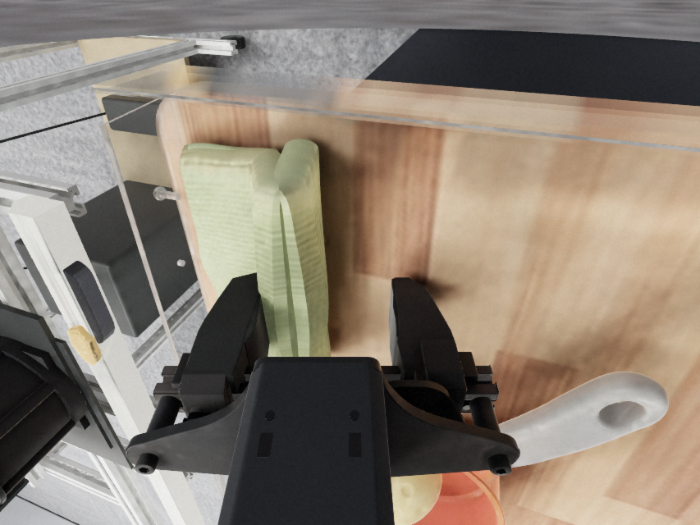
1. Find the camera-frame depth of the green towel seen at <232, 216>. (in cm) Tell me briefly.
About 15.9 cm.
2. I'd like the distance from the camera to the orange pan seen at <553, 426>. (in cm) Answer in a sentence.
I'd estimate 13.8 cm.
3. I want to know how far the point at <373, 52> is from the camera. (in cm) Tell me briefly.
Roughly 69.6 cm from the viewpoint.
